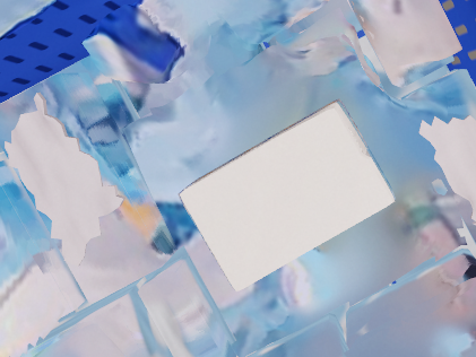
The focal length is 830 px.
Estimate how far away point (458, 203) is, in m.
0.695
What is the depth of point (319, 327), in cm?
71.1
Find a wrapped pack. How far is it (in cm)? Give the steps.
Pixel: (126, 53)
Endpoints: (100, 71), (200, 12)
Span in pixels = √((200 - 100)² + (71 - 12)²) = 116 px
True span ≈ 9.7 cm
Depth = focal length · true span / span in pixels = 830 · 9.7 / 116 = 69.4 cm
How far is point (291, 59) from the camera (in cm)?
69.8
